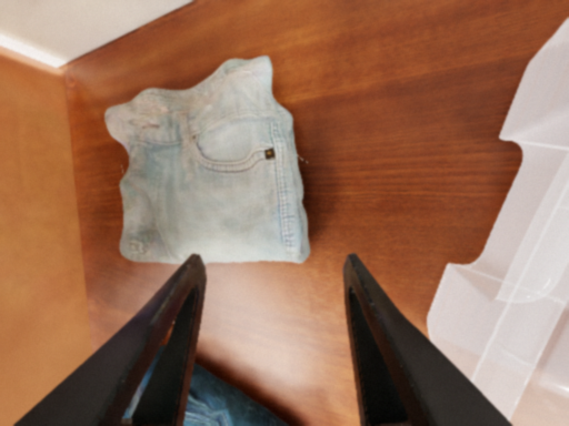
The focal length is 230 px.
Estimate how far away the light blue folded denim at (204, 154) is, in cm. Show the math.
True size: about 19.1 cm
Edges: (196, 84), (217, 261)
Apparent size = sqrt((217 - 196)^2 + (261 - 84)^2) = 178 px
Depth = focal length * true size / apparent size = 230 * 19.1 / 178 = 24.7 cm
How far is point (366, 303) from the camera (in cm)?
8.2
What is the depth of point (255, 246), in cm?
22.0
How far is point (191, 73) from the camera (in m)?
0.28
